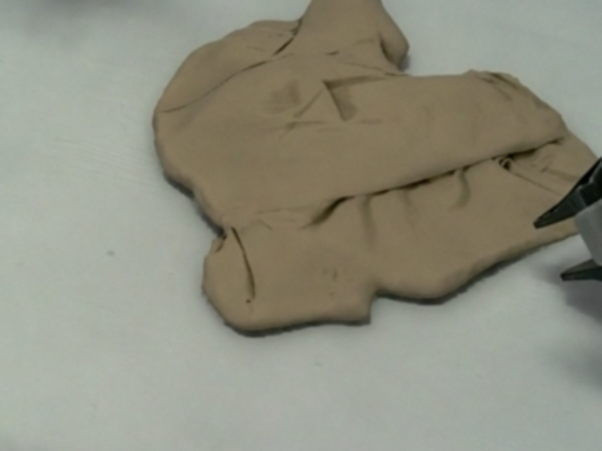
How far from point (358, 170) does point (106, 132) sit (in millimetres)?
245

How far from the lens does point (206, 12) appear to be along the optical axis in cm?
195.1

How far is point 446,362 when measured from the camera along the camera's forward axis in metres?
1.64

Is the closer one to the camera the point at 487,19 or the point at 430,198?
the point at 430,198

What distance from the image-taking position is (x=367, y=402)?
161.3 cm

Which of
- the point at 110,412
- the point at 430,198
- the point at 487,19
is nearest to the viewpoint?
the point at 110,412

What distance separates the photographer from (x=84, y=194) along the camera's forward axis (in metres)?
1.78

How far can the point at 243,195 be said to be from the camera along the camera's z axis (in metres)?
1.73

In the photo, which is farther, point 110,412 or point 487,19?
point 487,19

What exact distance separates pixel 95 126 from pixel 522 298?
0.42 meters

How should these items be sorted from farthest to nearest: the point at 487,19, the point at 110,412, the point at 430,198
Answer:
the point at 487,19
the point at 430,198
the point at 110,412

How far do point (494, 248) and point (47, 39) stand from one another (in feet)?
1.61

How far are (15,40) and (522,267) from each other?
1.747ft

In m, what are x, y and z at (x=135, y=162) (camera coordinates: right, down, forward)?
(-0.142, -0.055, 1.809)

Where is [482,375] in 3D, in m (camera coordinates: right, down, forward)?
(0.141, 0.116, 1.630)

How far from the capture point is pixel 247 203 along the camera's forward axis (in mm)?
1724

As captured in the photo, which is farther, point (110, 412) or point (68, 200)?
point (68, 200)

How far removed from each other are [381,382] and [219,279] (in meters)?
0.16

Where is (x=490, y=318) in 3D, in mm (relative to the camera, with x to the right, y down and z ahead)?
(151, 74, 1673)

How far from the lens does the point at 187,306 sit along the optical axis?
1687 millimetres

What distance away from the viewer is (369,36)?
6.093 ft

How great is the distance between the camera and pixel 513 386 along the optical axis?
1622mm

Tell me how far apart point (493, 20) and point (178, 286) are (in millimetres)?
432
